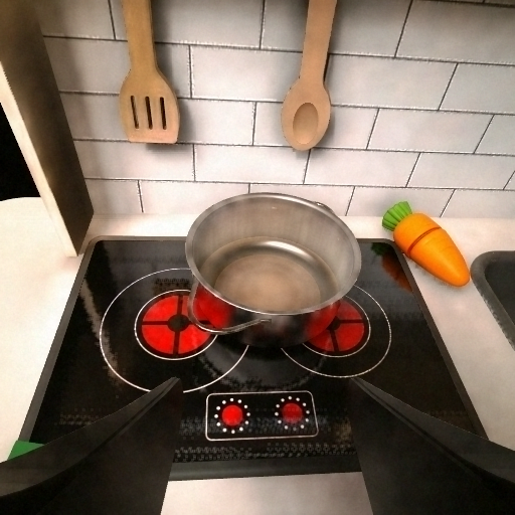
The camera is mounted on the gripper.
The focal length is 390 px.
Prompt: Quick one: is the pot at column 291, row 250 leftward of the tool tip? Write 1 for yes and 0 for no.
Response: 0

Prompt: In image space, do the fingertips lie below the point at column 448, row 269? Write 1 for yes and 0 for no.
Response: 1.

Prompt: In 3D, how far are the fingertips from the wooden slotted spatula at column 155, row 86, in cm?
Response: 22.2 centimeters from the fingertips.

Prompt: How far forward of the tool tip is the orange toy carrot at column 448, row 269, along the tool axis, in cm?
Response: About 16.8 centimeters.

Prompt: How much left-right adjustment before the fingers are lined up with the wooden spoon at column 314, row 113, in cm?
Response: Looks like 3.9 centimeters to the right.

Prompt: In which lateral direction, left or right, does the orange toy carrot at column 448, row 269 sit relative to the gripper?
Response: Pretty sure it's right.

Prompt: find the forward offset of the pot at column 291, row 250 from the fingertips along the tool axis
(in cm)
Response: Something like 19.8 centimeters.

